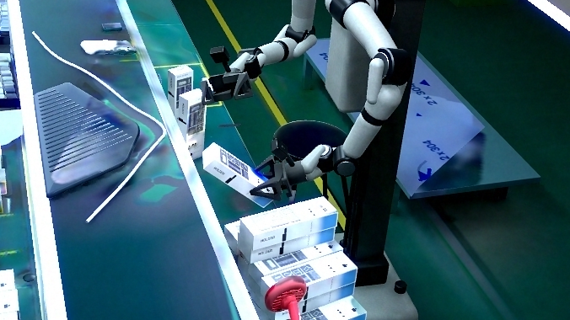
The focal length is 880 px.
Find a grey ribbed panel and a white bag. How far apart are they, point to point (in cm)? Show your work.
Grey ribbed panel: at (88, 136), depth ≈ 195.7 cm
White bag: at (90, 48), depth ≈ 232.8 cm
Gap across the image ≈ 24.8 cm
Depth gap = 232.8 - 195.7 = 37.1 cm
Distance = sqrt(gap across the image^2 + depth gap^2) = sqrt(24.8^2 + 37.1^2) = 44.6 cm
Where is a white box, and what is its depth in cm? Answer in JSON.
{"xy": [225, 164], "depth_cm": 216.2}
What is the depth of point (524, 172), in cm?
359.7
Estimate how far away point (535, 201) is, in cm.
381.7
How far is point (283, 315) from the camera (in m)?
1.85
